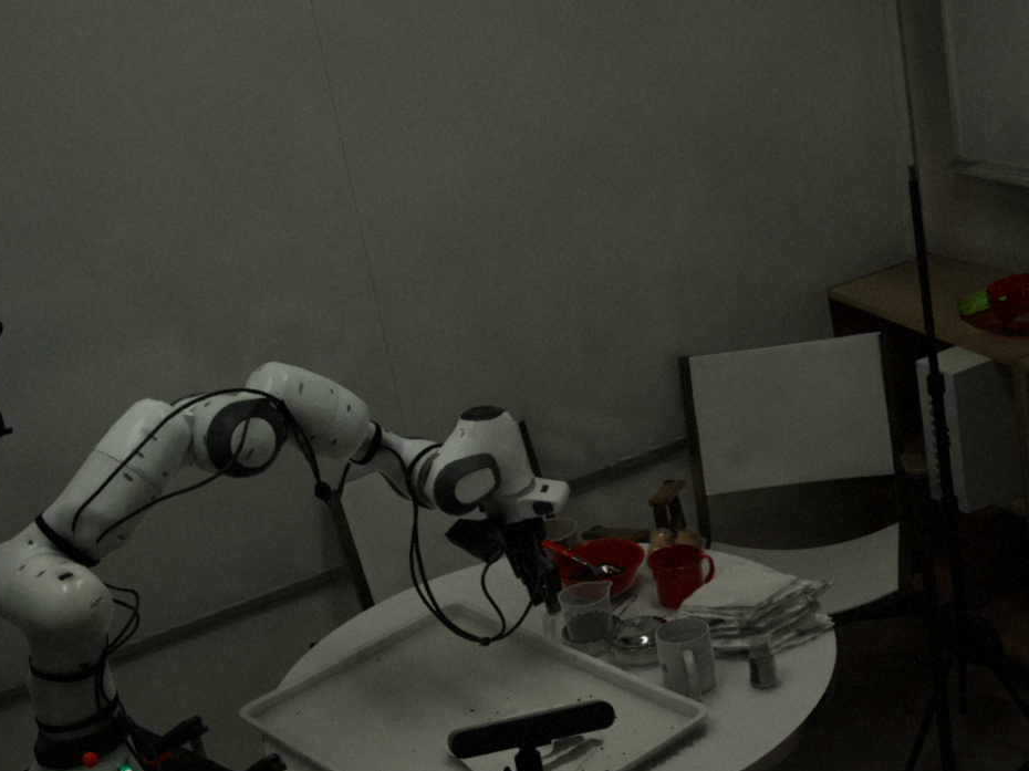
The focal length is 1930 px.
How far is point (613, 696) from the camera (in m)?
2.914
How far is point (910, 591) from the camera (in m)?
3.650
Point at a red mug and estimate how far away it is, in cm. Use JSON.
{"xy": [673, 564], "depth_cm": 319.6}
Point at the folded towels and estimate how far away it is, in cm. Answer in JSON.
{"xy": [733, 585], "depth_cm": 303.7}
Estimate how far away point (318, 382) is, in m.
2.711
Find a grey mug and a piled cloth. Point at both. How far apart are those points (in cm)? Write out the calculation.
Grey mug: at (689, 673), depth ≈ 281.6 cm
Piled cloth: at (791, 589), depth ≈ 297.6 cm
Gap in the image plane ≈ 20.7 cm
Depth gap = 297.6 − 281.6 = 16.0 cm
Distance = √(gap in the image plane² + depth gap²) = √(20.7² + 16.0²) = 26.2 cm
